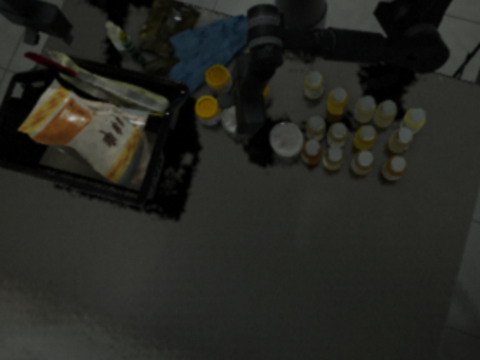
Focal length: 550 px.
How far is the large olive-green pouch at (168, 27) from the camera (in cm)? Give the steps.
Physical size ≈ 14.5 cm
Opposite edges: (156, 54), (179, 3)
Size in pixels = sqrt((179 - 156)^2 + (54 - 3)^2) = 56 px
Distance = focal length * physical size / size in pixels = 550 * 14.5 / 56 = 142.4 cm
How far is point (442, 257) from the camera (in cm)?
116.9
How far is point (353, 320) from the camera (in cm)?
115.6
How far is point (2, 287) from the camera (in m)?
1.256
